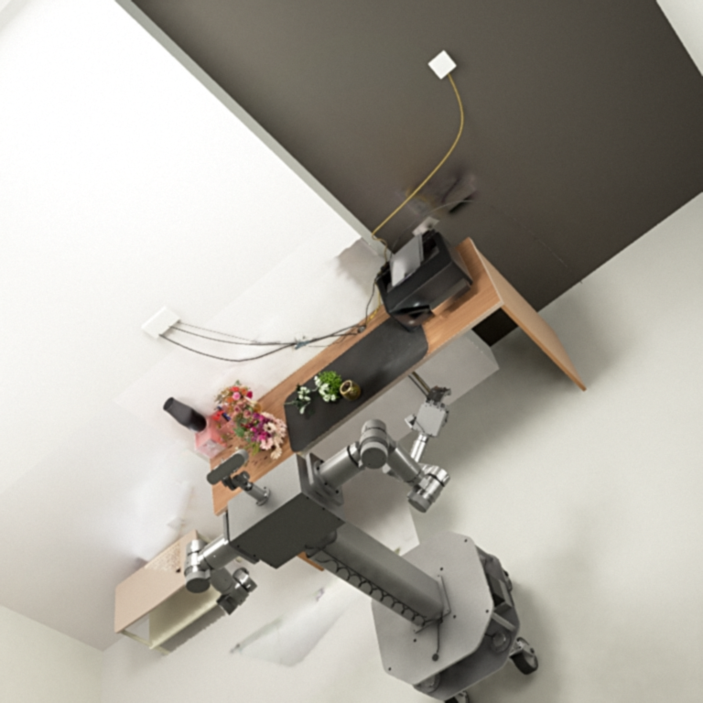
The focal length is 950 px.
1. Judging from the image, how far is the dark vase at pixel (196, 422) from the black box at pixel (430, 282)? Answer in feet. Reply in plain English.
That's roughly 4.4 feet.
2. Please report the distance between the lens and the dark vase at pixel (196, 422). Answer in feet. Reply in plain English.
Approximately 14.7 feet.
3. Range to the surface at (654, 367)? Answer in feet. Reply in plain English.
I'd estimate 13.3 feet.
